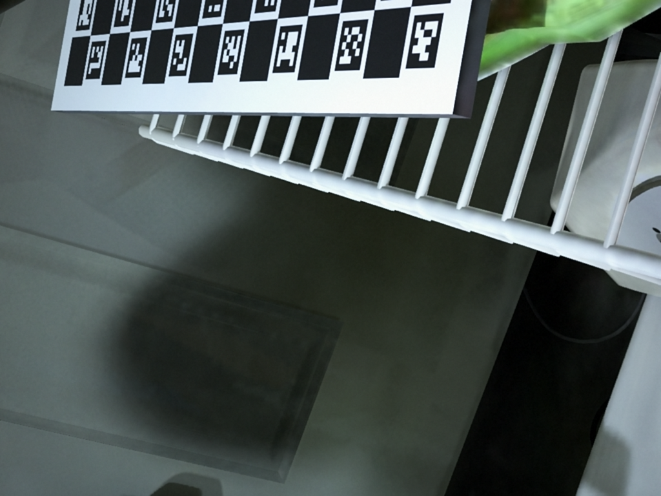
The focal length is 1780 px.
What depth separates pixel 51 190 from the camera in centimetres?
195.2

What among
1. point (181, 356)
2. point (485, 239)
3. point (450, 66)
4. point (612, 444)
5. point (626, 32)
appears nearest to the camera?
point (450, 66)

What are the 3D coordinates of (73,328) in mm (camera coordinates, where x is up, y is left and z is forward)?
(-91, 289, 2004)

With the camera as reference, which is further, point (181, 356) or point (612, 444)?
point (181, 356)

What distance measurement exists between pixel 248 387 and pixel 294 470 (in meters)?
0.131

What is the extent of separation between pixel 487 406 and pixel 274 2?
82.75 inches

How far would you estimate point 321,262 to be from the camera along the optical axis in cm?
211.9

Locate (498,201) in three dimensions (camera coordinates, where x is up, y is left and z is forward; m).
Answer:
(0.057, -0.208, 2.205)

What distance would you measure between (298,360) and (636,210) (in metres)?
1.376

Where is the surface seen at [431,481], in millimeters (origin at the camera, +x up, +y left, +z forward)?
(-297, -129, 2267)

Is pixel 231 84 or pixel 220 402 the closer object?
pixel 231 84

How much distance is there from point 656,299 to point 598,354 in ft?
5.048

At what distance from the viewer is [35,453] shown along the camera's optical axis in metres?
2.023

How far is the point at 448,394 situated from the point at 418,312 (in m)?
0.122

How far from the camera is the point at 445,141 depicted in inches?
84.66

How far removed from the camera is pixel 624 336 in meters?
2.406

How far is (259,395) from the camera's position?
2128mm

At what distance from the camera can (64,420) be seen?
2.033m

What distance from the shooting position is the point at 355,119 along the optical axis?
6.860ft

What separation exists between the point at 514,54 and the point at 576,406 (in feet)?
6.459

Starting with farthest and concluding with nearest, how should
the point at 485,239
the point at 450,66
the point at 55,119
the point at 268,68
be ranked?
1. the point at 485,239
2. the point at 55,119
3. the point at 268,68
4. the point at 450,66

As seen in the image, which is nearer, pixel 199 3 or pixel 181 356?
pixel 199 3

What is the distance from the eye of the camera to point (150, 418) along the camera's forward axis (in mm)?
2074
